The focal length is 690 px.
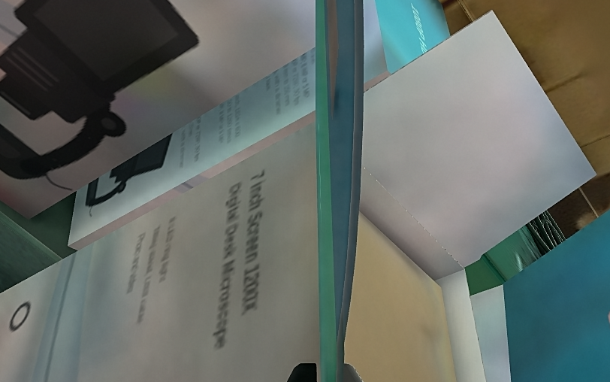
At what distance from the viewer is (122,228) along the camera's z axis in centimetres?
27.4

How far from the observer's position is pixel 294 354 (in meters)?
0.18

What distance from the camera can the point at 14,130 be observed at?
0.36 m

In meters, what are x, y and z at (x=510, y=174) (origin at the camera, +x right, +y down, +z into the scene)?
(0.078, -0.006, 0.261)

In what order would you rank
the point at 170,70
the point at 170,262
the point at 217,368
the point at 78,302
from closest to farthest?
the point at 217,368 → the point at 170,262 → the point at 78,302 → the point at 170,70

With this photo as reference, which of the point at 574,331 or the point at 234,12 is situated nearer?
the point at 574,331

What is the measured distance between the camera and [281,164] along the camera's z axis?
0.757 ft

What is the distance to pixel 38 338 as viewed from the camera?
26.7 cm

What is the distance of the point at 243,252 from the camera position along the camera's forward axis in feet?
0.71

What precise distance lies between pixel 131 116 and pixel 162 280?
137mm

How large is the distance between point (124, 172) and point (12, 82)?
0.10 meters

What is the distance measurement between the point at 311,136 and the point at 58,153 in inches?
7.73

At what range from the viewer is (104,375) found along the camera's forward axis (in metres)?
0.23

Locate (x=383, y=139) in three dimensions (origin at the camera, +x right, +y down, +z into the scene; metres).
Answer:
(0.028, -0.018, 0.241)

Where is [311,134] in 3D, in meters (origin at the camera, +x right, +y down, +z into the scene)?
(0.002, -0.019, 0.229)

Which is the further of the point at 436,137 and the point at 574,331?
the point at 574,331

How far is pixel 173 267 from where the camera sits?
0.24 m

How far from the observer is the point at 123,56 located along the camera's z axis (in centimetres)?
32.2

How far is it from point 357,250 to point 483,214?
0.06 meters

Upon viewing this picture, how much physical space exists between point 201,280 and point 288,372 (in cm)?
5.6

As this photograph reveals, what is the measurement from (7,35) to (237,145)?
123mm

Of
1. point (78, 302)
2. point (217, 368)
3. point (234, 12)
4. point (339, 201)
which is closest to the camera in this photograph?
point (339, 201)
